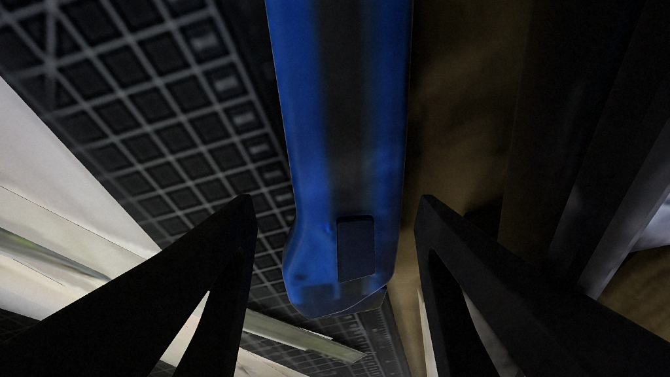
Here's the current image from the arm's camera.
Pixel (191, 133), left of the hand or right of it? left
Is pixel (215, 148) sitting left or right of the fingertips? left
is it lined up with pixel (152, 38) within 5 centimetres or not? no
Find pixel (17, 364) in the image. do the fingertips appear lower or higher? higher
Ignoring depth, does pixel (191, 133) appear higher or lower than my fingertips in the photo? higher
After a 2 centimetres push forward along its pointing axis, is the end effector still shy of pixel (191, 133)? no
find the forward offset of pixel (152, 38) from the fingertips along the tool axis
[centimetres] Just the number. 0.8
